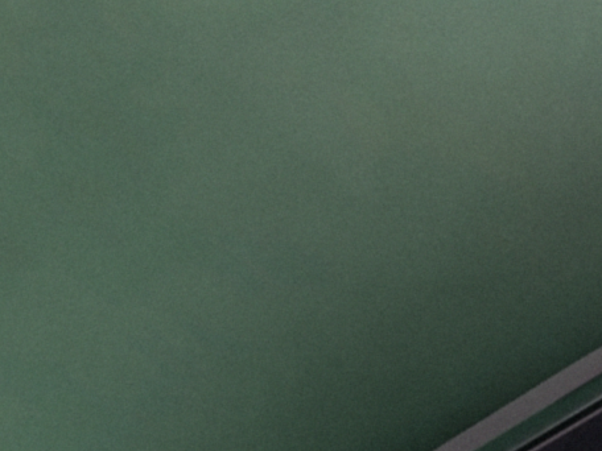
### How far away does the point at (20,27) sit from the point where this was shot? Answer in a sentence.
It's 0.187 meters away.

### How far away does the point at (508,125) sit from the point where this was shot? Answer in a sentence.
It's 0.185 meters away.

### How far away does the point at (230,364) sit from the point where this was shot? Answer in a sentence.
It's 0.209 meters away.

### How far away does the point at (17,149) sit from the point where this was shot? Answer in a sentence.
It's 0.196 meters away.

